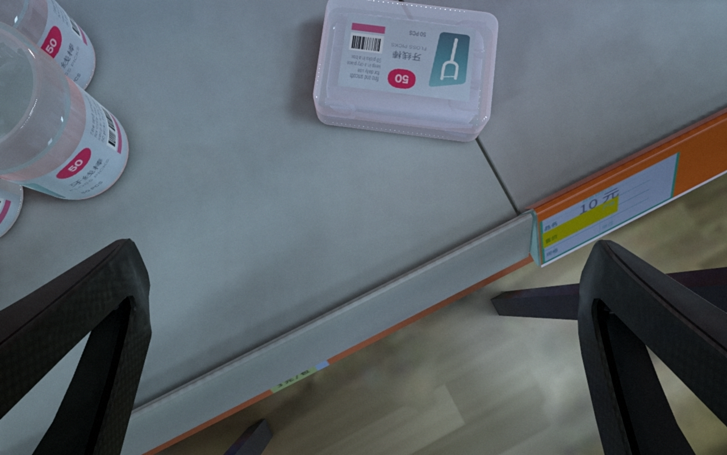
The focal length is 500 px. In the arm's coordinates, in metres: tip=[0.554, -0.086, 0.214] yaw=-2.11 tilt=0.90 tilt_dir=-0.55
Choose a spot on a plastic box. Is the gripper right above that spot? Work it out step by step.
Plastic box: pixel (409, 48)
Going straight down, the gripper lands at: (358, 287)
Offset right in the picture ≈ 0.024 m
Offset up in the picture ≈ 0.109 m
Picture right, in the arm's axes = (cos(yaw), sin(yaw)) = (cos(-2.11), sin(-2.11)) = (-0.513, -0.858)
Picture up, in the arm's axes = (-sin(yaw), cos(yaw)) = (0.858, -0.513)
Move = offset right × picture right + offset up × picture up = 0.024 × (-0.513, -0.858) + 0.109 × (0.858, -0.513) = (0.081, -0.077) m
New position = tip + move = (0.554, -0.086) + (0.081, -0.077) = (0.635, -0.163) m
Length of the move = √(0.081² + (-0.077)²) = 0.112 m
Lined up (within 0.02 m)? 0.112 ≥ 0.02, so no
